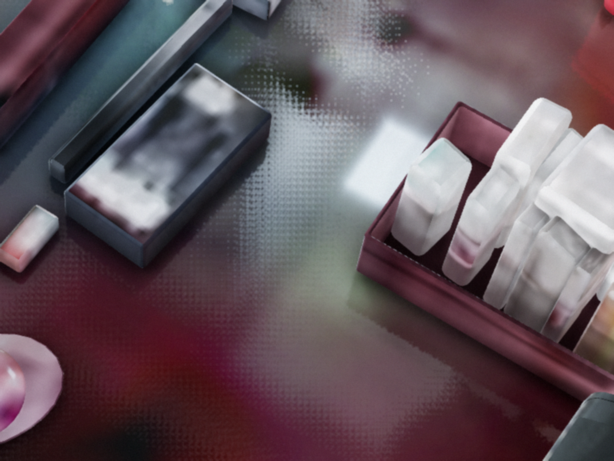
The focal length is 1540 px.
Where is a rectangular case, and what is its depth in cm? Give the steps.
Location: (140, 166)
Opposite edges: (97, 236), (237, 89)
Span in the image = √((237 − 97)² + (236 − 89)²) = 203 px
True span ≈ 10.6 cm
Depth = focal length × true span / span in the image = 1540 × 10.6 / 203 = 80.4 cm
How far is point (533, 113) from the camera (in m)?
0.733
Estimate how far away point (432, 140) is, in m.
0.767
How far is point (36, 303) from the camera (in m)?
0.739
